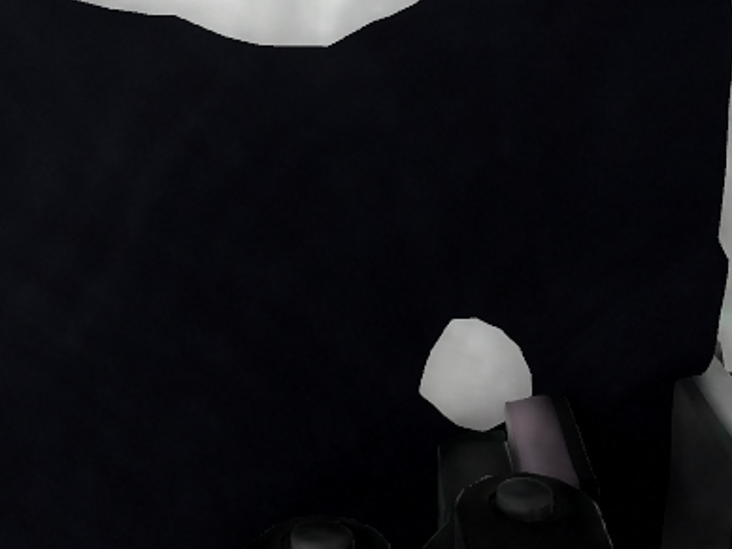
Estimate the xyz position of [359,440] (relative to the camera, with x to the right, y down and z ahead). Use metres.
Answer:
(-0.001, 0.016, 0.140)

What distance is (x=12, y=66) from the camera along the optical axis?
0.106 metres

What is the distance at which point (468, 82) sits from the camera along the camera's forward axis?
11.5 centimetres

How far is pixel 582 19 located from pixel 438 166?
0.70 inches

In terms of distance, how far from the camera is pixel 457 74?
0.373 ft

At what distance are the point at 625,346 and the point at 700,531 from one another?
0.020m

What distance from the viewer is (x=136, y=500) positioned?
128 mm

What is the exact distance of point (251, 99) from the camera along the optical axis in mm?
108

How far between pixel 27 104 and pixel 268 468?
0.044 metres

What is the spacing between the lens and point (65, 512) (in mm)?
128

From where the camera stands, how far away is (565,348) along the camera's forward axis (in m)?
0.146

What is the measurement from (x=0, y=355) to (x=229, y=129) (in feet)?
0.084

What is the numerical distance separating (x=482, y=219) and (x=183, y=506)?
0.124ft

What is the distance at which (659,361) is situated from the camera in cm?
14.7

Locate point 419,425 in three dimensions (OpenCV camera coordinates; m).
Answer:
(0.005, 0.015, 0.146)

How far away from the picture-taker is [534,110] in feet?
0.388

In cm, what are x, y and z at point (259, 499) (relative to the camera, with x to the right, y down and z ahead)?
(-1.0, 2.1, 13.5)

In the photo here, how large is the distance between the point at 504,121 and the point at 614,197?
0.017m
